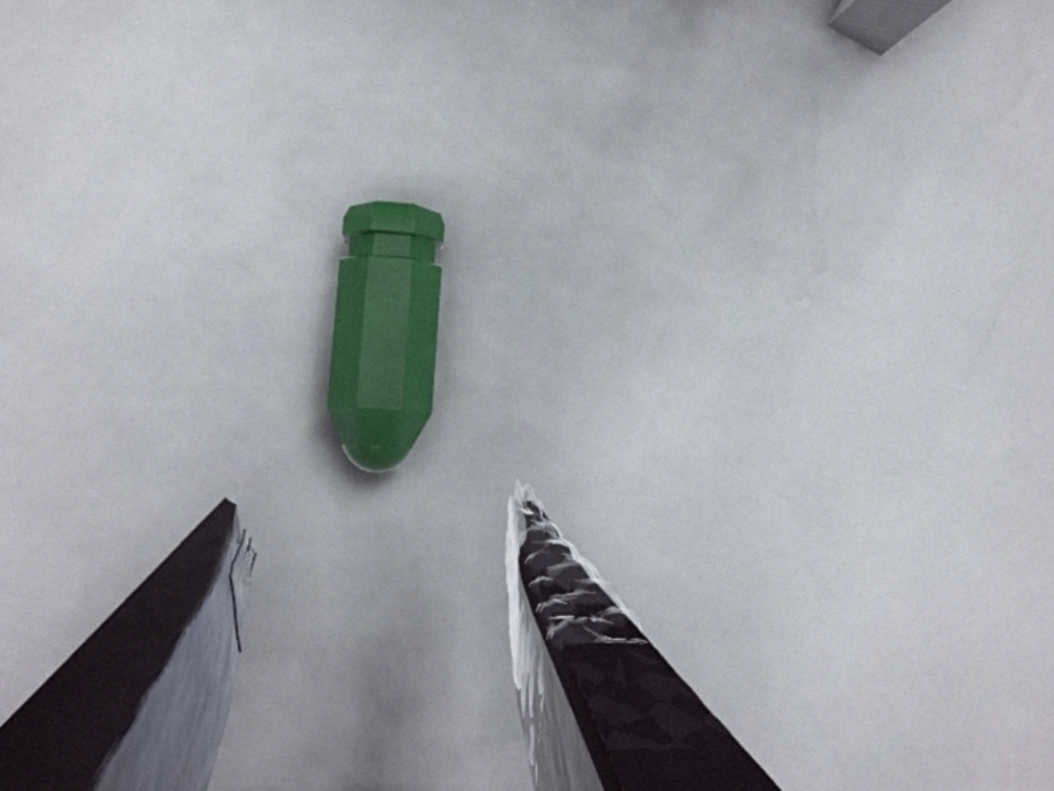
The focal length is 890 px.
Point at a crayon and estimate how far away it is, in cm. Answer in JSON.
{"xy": [378, 390], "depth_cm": 13.9}
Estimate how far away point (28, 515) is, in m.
0.148
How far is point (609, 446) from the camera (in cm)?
15.8
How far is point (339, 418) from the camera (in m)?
0.142
